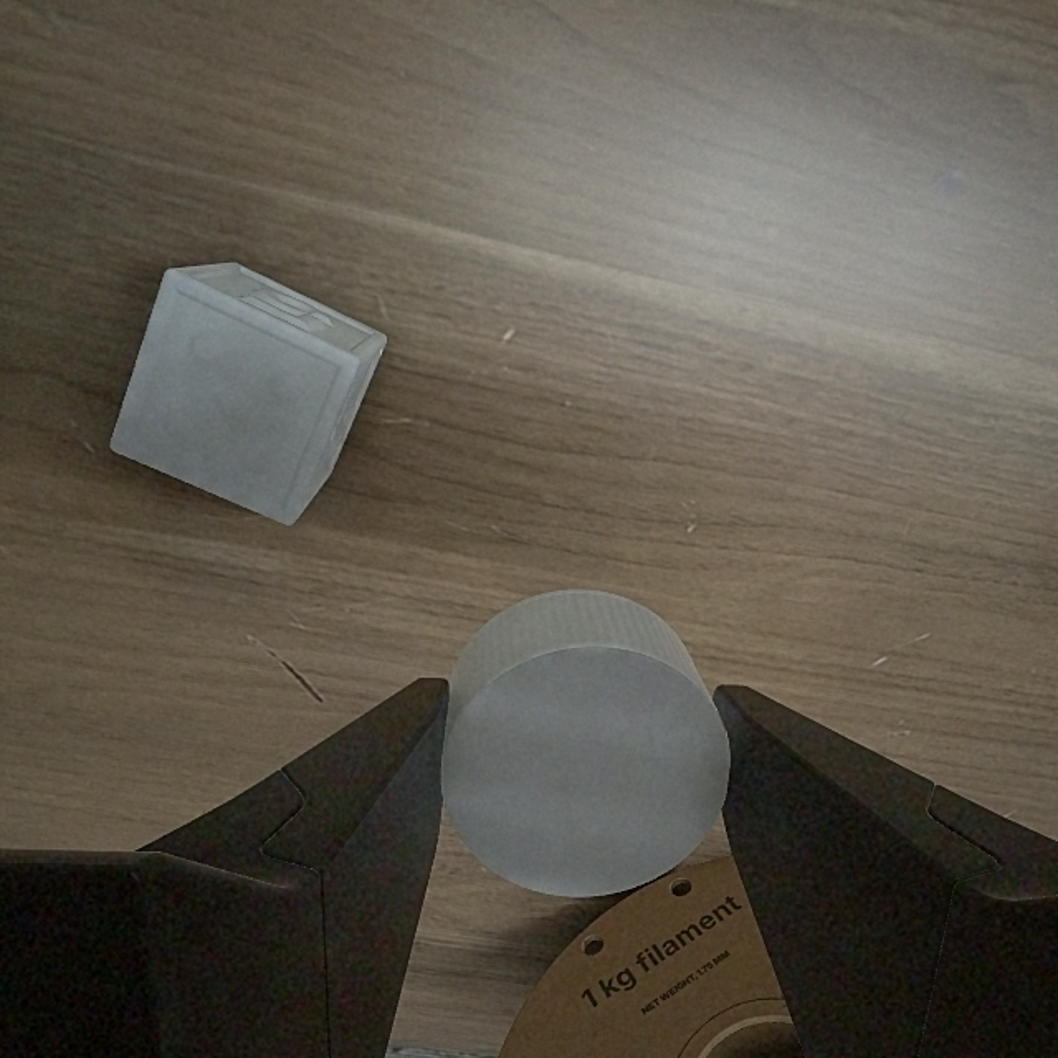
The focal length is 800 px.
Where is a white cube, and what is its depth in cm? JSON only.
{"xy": [235, 414], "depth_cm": 21.4}
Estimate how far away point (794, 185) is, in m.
0.24
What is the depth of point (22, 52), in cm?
22.9
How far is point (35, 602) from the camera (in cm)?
28.9
